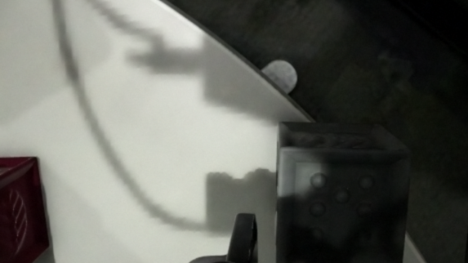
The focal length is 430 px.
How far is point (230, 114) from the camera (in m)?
0.230
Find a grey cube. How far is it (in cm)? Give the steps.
Location: (327, 176)
Opposite edges: (275, 193), (408, 197)
Apparent span = sqrt((408 - 275)^2 + (197 - 193)^2) = 133 px
Real span ≈ 5.5 cm
Depth = focal length * real span / apparent span = 430 * 5.5 / 133 = 17.8 cm
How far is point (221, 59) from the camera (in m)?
0.224
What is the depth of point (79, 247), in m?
0.246
